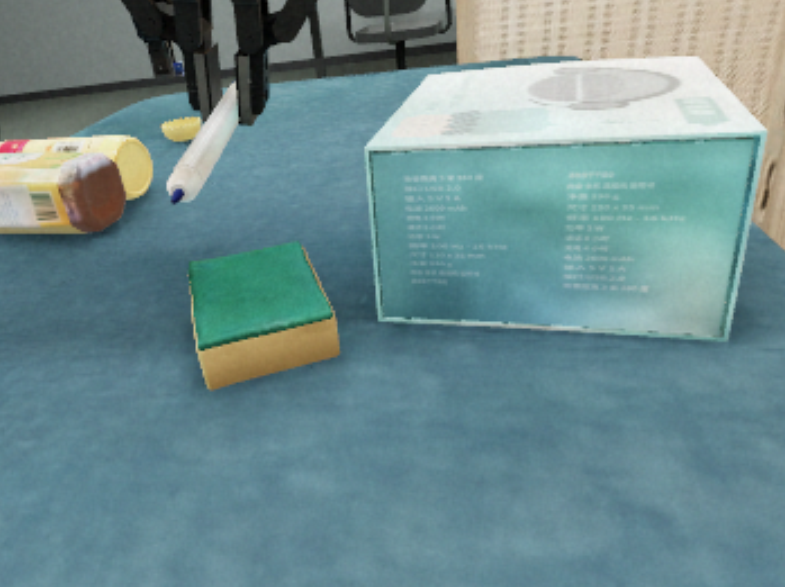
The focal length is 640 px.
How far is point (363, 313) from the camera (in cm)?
34.1
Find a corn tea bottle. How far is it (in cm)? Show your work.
Location: (14, 187)
Opposite edges: (22, 153), (22, 233)
Apparent size = 233 - 153 = 80 px
Real size ≈ 6.5 cm
Distance from the camera = focal length × real size / apparent size = 640 × 6.5 / 80 = 52.0 cm
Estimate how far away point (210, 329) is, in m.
0.295
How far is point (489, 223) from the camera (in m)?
0.288
